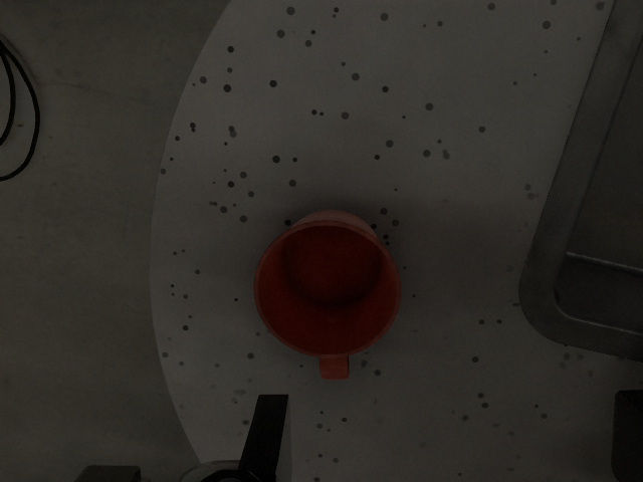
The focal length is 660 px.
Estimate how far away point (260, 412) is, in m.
0.143
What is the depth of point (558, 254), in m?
0.286
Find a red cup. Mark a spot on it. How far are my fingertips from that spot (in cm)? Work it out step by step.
Where the fingertips would meet: at (443, 403), depth: about 16.4 cm
Red cup: at (326, 286), depth: about 29.5 cm
Ahead = object depth - fingertip depth = 29.5 - 16.4 = 13.1 cm
Right of the fingertips: about -2.8 cm
Down from the fingertips: about -2.0 cm
Straight-line distance = sqrt(ahead^2 + right^2 + down^2) = sqrt(13.1^2 + (-2.8)^2 + (-2.0)^2) = 13.5 cm
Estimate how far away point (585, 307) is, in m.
0.305
